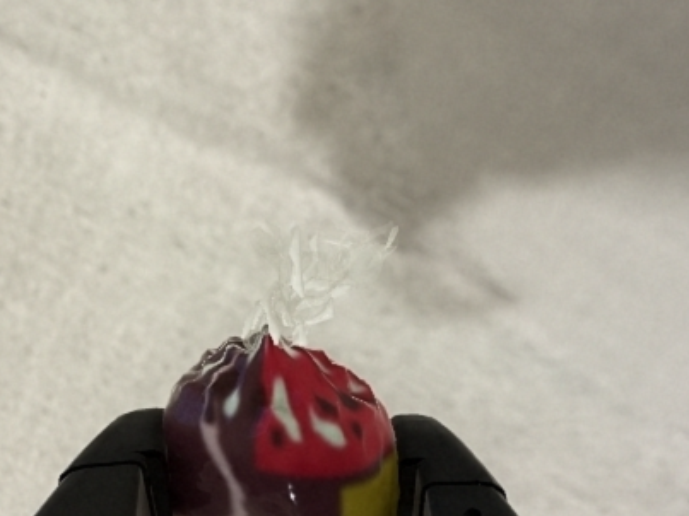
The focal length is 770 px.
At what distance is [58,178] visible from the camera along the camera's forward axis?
0.135 metres

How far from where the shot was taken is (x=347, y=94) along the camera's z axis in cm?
11.9

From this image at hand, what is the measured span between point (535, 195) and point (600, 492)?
0.055m

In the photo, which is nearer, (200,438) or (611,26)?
(200,438)

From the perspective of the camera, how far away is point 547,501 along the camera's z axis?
14.0 centimetres

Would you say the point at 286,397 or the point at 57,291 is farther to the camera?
the point at 57,291

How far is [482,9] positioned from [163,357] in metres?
0.085

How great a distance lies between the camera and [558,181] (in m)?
0.118

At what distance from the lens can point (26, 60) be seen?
0.420 ft

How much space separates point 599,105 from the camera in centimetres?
11.3

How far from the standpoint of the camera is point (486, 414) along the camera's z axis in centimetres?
13.6

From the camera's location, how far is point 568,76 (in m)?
0.112

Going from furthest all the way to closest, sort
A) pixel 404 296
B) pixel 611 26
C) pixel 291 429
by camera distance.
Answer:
pixel 404 296, pixel 611 26, pixel 291 429

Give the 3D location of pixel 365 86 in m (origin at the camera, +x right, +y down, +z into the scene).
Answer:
(0.003, -0.027, 0.118)

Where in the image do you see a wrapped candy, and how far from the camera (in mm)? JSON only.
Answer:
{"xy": [323, 467], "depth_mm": 74}

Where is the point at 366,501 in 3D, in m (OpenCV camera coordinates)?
(0.002, 0.024, 0.076)

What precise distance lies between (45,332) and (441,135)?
0.285ft

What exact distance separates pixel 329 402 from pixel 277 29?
0.216 ft
